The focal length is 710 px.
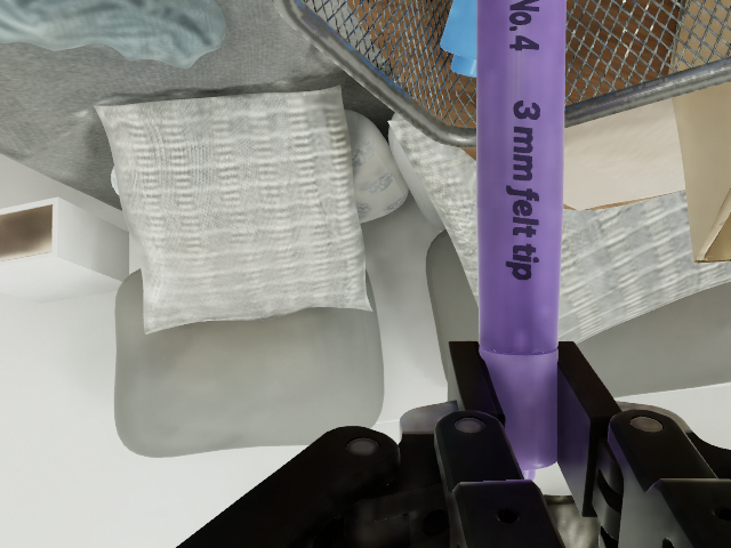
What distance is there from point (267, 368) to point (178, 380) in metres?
0.206

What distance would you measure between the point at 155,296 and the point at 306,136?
0.441m

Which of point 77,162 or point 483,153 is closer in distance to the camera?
point 483,153

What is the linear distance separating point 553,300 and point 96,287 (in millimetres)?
1826

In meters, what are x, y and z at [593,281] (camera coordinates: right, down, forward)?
(0.341, 0.011, 1.058)

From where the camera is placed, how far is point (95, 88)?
3.860 feet

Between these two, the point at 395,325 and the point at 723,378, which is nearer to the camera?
the point at 723,378

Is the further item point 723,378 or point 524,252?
point 723,378

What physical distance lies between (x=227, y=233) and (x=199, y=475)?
73.5 cm

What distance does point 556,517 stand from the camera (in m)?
1.424

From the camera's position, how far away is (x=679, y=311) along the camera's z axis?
1251 mm

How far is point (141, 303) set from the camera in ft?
5.050

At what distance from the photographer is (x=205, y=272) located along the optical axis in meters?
1.273

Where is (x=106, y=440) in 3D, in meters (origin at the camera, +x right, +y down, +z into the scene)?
(-0.649, 0.417, 1.774)

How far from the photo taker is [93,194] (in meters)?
1.663

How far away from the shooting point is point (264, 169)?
1.181 metres

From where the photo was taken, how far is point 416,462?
0.120 m

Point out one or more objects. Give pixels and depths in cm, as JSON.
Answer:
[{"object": "wire mesh basket", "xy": [348, 63], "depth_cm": 15.7}]
